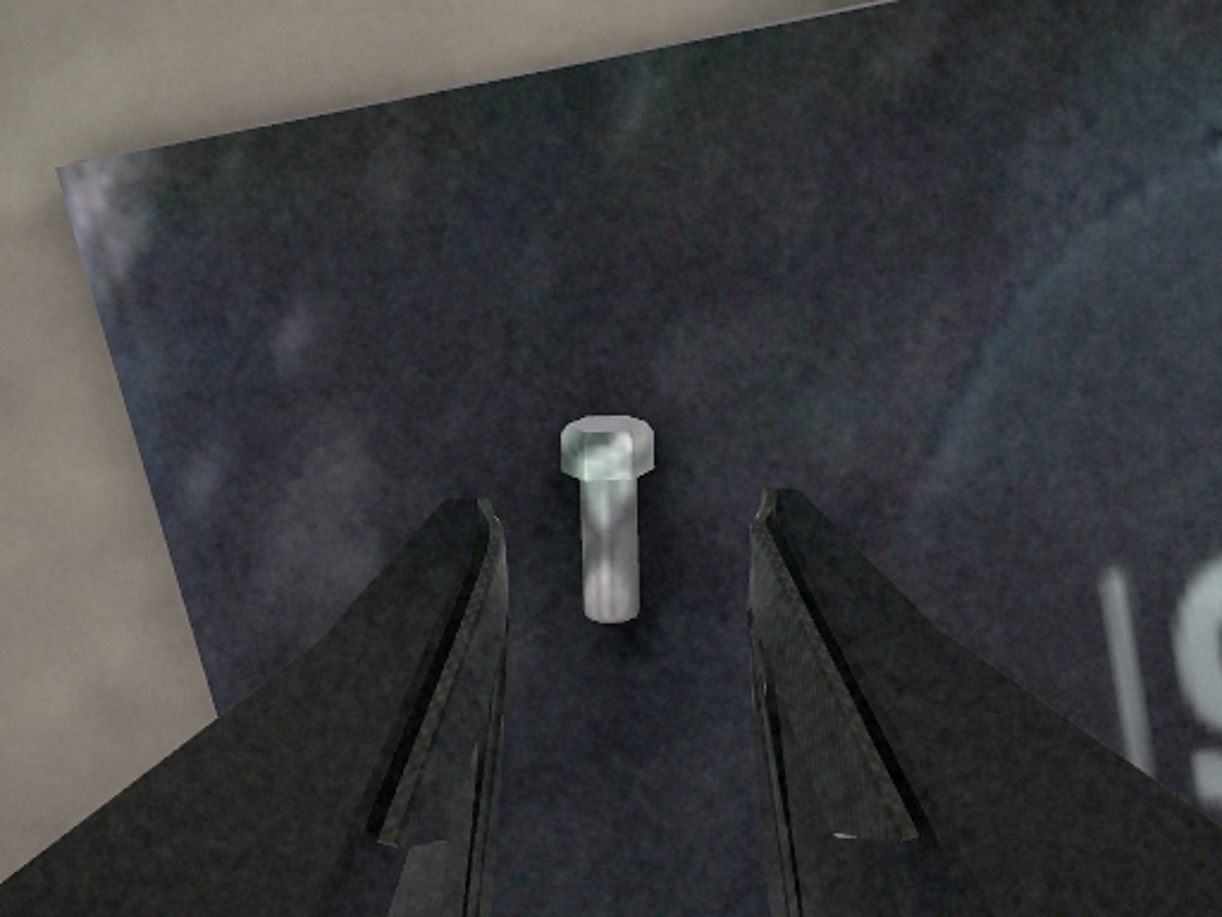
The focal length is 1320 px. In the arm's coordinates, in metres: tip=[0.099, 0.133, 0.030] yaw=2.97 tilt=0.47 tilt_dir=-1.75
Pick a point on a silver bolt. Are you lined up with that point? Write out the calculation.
Silver bolt: at (602, 438)
Spot straight below the gripper: (630, 536)
Offset right in the image ≈ -0.003 m
Offset up in the image ≈ 0.012 m
Image right, in the arm's axes = (cos(yaw), sin(yaw)) = (cos(2.97), sin(2.97)) = (-0.985, 0.171)
Image up, in the arm's axes = (-sin(yaw), cos(yaw)) = (-0.171, -0.985)
Move = offset right × image right + offset up × image up = -0.003 × (-0.985, 0.171) + 0.012 × (-0.171, -0.985) = (0.001, -0.012) m
Target = tip + move = (0.099, 0.133) + (0.001, -0.012) = (0.100, 0.121) m
Distance to move = √(0.001² + (-0.012)²) = 0.012 m
Lined up (within 0.02 m)? 0.012 < 0.02, so yes
